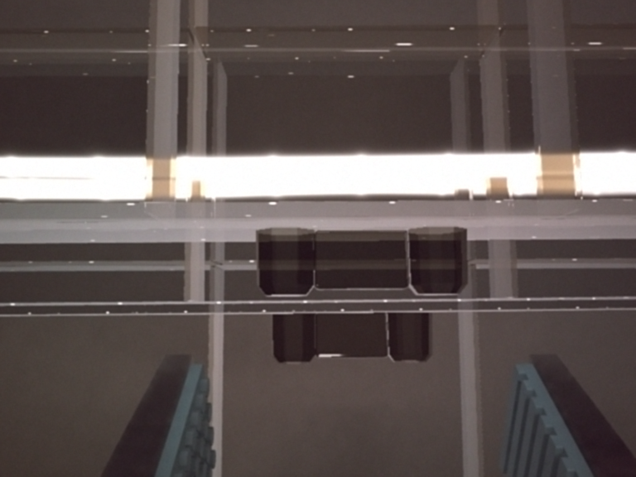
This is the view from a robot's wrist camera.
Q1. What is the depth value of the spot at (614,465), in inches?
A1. 3.2 in

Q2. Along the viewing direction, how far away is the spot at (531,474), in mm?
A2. 95 mm

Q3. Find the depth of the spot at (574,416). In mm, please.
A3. 89 mm

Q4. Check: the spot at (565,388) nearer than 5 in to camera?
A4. yes

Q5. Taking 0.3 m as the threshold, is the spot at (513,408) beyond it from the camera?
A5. no

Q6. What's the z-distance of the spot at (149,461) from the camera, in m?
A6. 0.081 m

